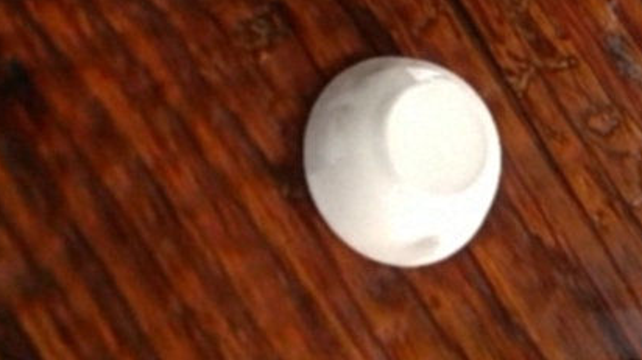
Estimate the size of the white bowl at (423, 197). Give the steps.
True size ≈ 9.2 cm
Edges: (402, 57), (402, 266)
Apparent size = 266 − 57 = 209 px
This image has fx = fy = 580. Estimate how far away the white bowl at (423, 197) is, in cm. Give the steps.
Distance from the camera = focal length × true size ÷ apparent size = 580 × 9.2 ÷ 209 = 25.5 cm
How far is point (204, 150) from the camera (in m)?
0.252
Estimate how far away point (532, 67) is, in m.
0.318
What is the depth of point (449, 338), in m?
0.260
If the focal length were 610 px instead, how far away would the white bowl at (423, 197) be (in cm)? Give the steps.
Distance from the camera = focal length × true size ÷ apparent size = 610 × 9.2 ÷ 209 = 26.9 cm
